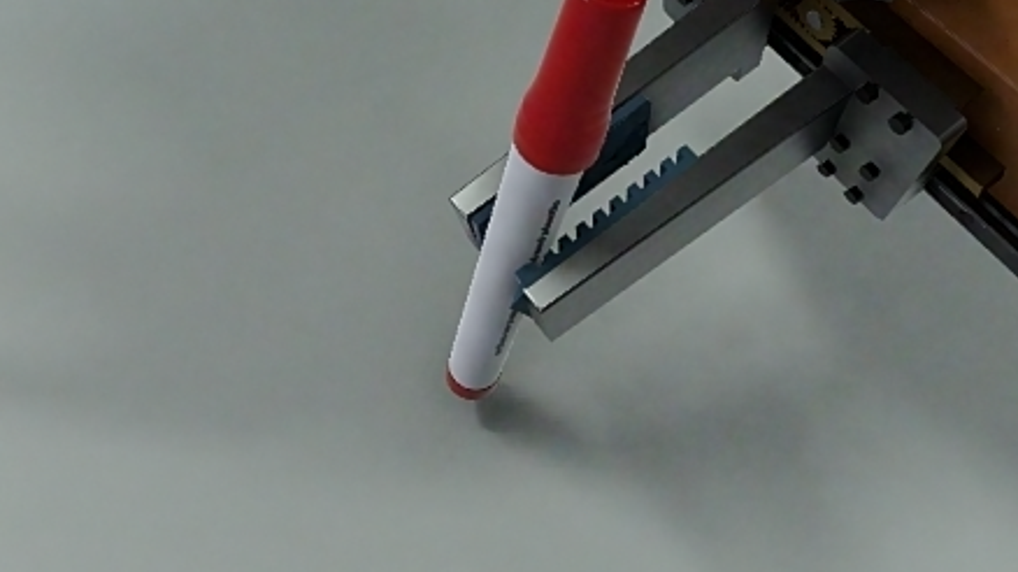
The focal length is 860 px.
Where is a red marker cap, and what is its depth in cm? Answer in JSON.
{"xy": [582, 38], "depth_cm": 11.1}
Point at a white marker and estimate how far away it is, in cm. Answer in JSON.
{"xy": [533, 208], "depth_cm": 14.1}
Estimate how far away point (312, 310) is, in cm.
23.1
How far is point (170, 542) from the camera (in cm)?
19.4
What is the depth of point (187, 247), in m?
0.23
